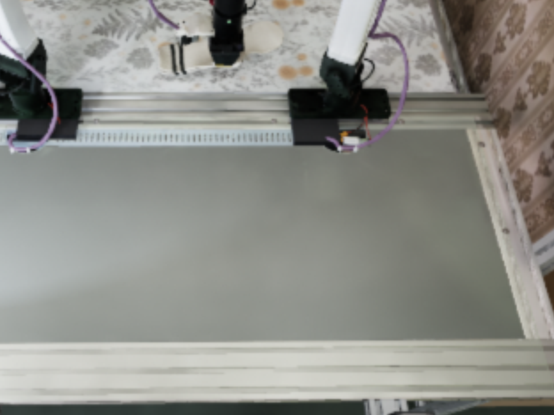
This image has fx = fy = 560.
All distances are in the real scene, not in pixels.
direct distance pixel <29, 80>–pixel <380, 80> ... 0.708 m.
depth to pixel <29, 80> ... 0.968 m.
d(pixel <125, 45>, pixel <82, 7>) ... 0.150 m.
pixel <82, 7> z distance from camera ... 1.191 m.
camera depth of pixel <86, 23> ... 1.172 m.
depth of pixel <125, 45> ... 1.159 m.
distance camera to pixel <71, 86> ... 1.094 m.
